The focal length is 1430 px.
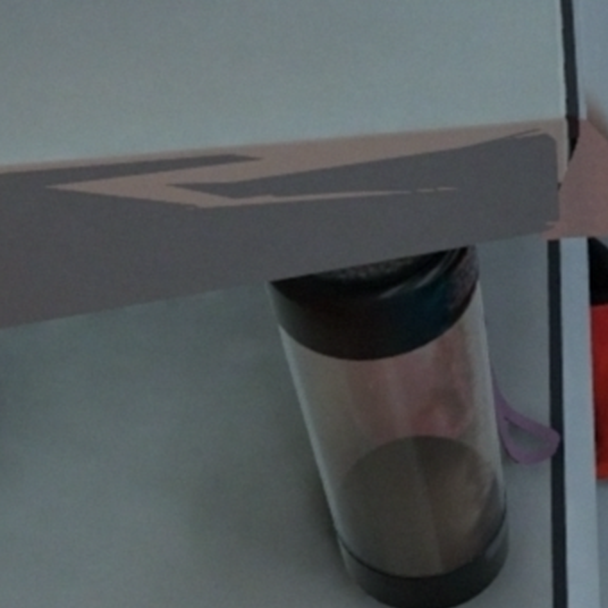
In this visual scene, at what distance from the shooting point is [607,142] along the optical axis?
25.2 centimetres

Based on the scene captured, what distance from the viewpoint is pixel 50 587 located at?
653 mm

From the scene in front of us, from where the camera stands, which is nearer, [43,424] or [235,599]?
[235,599]

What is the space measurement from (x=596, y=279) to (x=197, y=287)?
1163 mm

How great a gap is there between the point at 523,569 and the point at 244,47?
39.4cm

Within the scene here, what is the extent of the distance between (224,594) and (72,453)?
11.9 centimetres

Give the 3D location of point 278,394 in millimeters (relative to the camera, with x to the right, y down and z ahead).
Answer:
(-13, 45, 706)

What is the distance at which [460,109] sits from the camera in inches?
9.99

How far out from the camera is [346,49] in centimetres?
27.0

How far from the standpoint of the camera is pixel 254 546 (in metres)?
0.65

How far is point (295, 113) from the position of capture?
0.26 metres

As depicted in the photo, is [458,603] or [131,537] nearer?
[458,603]

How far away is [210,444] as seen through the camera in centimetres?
69.3

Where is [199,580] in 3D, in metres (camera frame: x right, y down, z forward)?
(-0.047, 0.125, 0.642)

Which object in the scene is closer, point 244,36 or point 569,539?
point 244,36

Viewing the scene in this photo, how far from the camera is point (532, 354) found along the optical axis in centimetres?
69.5

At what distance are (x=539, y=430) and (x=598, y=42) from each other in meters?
0.40
